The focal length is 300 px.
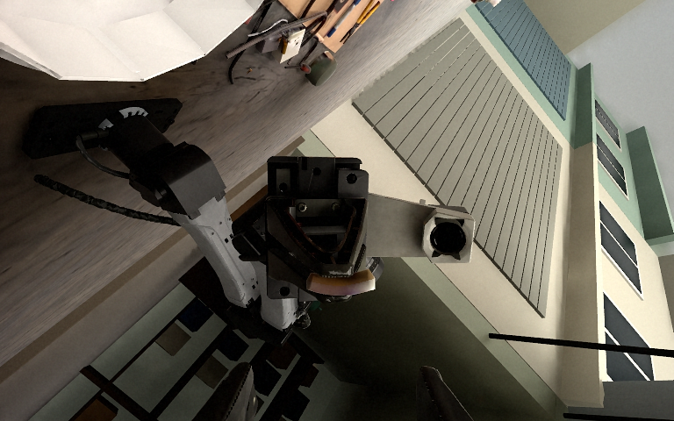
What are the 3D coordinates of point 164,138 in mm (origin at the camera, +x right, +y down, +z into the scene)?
(-230, -97, 399)

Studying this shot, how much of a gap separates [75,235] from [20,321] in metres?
0.372

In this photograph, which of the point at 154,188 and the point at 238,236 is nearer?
the point at 238,236

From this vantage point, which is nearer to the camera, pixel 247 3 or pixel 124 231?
pixel 247 3

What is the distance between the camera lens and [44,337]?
96.8cm

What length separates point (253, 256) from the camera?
1.030 ft

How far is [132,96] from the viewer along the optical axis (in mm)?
390

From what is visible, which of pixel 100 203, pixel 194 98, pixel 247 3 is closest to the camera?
pixel 247 3

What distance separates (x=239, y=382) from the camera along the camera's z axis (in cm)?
8.0

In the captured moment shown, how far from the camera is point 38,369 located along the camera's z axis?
1161mm

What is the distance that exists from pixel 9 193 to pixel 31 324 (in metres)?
0.706

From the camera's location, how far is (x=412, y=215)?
209 mm

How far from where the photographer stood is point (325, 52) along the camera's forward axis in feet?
2.824

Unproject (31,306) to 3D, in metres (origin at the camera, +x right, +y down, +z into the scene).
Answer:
(-0.720, 0.226, 0.703)

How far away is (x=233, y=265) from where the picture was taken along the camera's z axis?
1.483 feet

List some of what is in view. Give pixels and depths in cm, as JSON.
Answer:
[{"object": "dark green squat cylinder", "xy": [319, 67], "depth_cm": 85.6}, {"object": "yellow handled pliers", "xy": [362, 17], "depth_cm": 82.6}]

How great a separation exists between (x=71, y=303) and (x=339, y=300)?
47.34 inches

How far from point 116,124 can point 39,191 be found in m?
0.154
